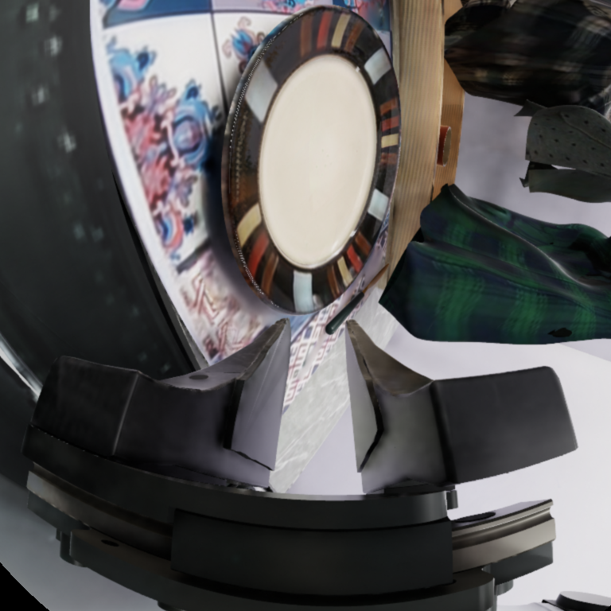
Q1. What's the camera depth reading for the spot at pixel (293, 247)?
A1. Approx. 7.9 inches

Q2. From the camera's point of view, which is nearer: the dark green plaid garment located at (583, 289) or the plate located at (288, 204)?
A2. The plate

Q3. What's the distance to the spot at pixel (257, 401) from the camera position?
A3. Approx. 3.6 inches

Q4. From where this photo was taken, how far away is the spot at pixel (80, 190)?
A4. Approx. 3.3 inches

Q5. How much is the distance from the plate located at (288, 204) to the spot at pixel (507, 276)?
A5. Approx. 9.6 inches

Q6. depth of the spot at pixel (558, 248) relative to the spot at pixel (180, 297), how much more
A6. Approx. 10.1 inches

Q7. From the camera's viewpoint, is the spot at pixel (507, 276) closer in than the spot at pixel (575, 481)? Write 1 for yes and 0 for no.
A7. 1

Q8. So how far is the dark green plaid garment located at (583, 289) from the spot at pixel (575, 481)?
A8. Approx. 20.0 inches

